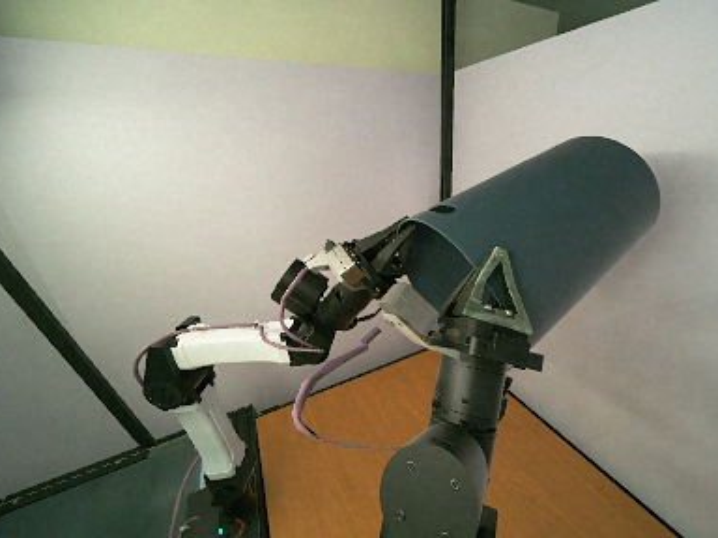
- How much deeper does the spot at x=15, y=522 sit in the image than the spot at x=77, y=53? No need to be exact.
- Around 16 cm.
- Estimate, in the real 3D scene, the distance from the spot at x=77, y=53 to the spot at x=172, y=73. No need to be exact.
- Around 14 cm.
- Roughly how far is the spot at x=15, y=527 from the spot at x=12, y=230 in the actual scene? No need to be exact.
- Around 65 cm.
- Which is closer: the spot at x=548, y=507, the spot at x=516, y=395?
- The spot at x=548, y=507.
